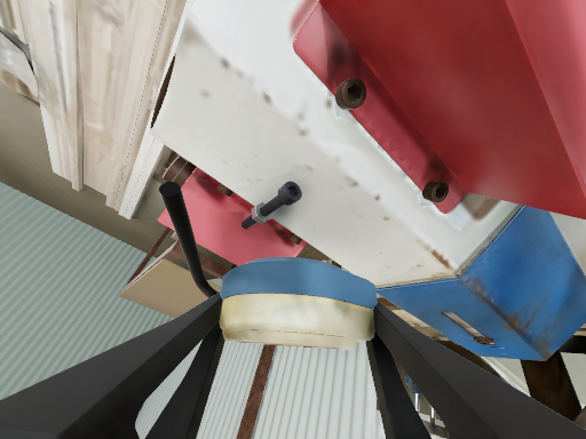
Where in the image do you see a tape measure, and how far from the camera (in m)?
(263, 301), 0.077 m

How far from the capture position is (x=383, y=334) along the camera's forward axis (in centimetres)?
8.3

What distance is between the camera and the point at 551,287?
168mm

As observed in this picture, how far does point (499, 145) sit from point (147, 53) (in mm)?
1472

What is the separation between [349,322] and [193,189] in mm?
118

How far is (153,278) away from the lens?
1.206 metres

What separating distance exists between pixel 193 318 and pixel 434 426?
0.361m

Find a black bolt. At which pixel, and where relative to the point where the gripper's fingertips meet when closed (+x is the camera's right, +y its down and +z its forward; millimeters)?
(284, 194), offset (-6, -51, -9)

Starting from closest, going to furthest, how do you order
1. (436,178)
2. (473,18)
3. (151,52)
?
(473,18) → (436,178) → (151,52)

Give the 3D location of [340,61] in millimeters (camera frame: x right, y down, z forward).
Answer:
(16, -54, 78)

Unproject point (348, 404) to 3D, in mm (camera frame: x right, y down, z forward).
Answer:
(356, 1184, 1472)

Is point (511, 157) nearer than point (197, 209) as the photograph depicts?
Yes

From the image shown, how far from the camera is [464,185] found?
0.360ft

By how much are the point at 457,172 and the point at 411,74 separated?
0.054m

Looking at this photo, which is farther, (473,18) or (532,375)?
(532,375)

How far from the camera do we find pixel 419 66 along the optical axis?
0.220ft

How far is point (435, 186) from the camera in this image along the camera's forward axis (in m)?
0.101

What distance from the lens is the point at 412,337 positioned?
2.72 inches

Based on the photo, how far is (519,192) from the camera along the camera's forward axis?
0.285ft
